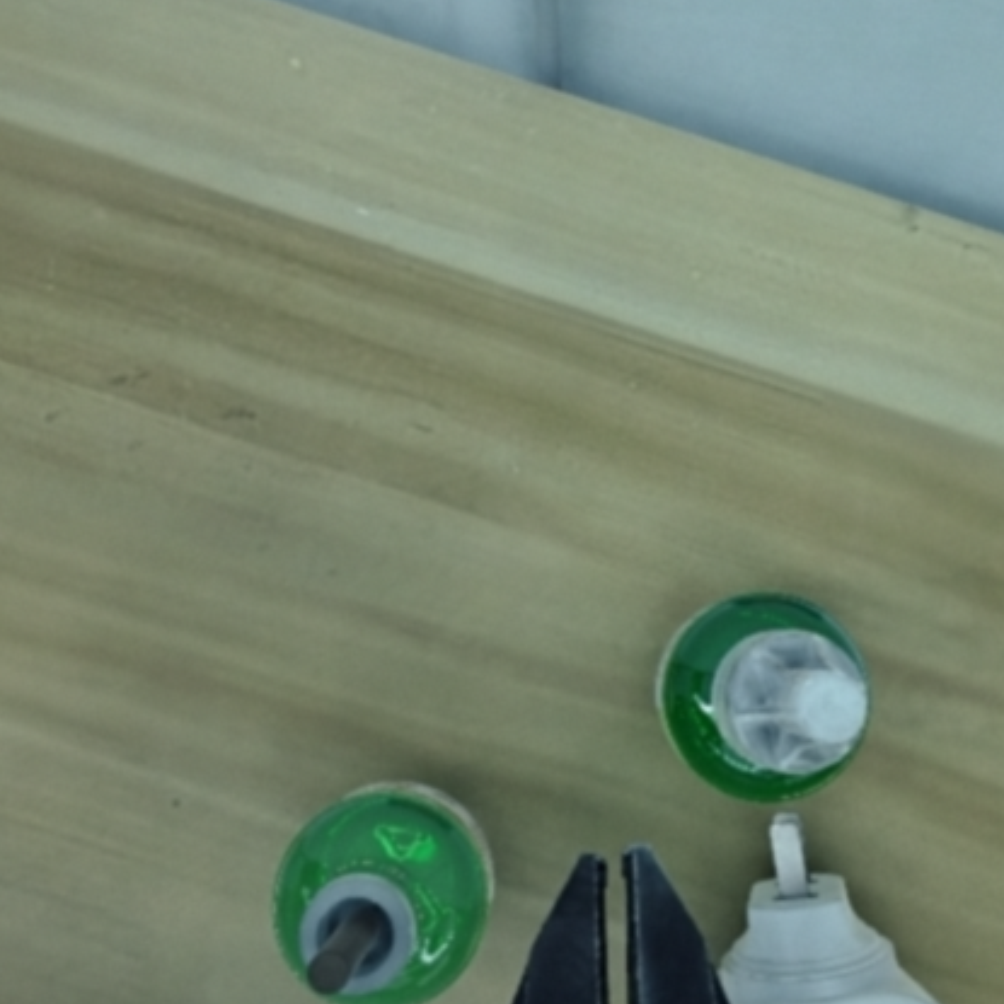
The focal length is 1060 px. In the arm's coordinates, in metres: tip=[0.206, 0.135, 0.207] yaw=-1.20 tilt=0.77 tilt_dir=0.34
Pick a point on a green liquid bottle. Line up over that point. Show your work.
Green liquid bottle: pixel (349, 932)
Where the gripper would land: (583, 764)
Gap right in the picture ≈ -0.042 m
Gap up in the picture ≈ -0.022 m
Picture right, in the arm's axes = (cos(yaw), sin(yaw)) = (cos(-1.20), sin(-1.20)) = (0.362, -0.932)
Picture up, in the arm's axes = (-sin(yaw), cos(yaw)) = (0.932, 0.362)
Move = gap right * picture right + gap up * picture up = -0.042 * (0.362, -0.932) + (-0.022) * (0.932, 0.362) = (-0.036, 0.031) m
New position = tip + move = (0.206, 0.135) + (-0.036, 0.031) = (0.170, 0.166) m
Length of the move = sqrt((-0.036)^2 + 0.031^2) = 0.048 m
Lined up before the move (within 0.02 m)? 0.048 >= 0.02, so no
